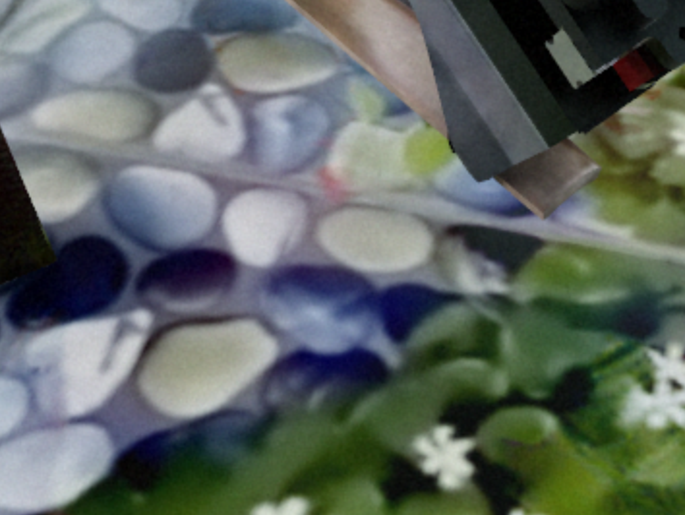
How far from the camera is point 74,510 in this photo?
41.1 cm

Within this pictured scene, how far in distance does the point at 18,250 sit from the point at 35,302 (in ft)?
0.069

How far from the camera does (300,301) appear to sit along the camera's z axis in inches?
17.97

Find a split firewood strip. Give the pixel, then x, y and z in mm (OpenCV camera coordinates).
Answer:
(335, 10), at (-2, -64, 302)

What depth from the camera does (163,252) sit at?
18.85 inches

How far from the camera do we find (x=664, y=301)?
17.25 inches

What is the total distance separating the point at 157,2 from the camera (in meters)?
0.579

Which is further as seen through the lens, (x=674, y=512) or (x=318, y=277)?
(x=318, y=277)

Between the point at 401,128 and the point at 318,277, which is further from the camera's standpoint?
the point at 401,128

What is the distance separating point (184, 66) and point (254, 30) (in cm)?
3.9

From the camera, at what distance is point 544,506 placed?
39.1 centimetres

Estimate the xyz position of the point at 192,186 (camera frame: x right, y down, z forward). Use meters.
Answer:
(-0.062, -0.030, 0.500)

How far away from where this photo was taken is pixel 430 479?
0.402 m

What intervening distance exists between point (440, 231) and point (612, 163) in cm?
8.2

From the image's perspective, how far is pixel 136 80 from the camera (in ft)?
1.788

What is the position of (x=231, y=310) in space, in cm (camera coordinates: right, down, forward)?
(-4.2, 2.0, 45.7)

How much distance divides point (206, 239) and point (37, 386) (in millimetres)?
86
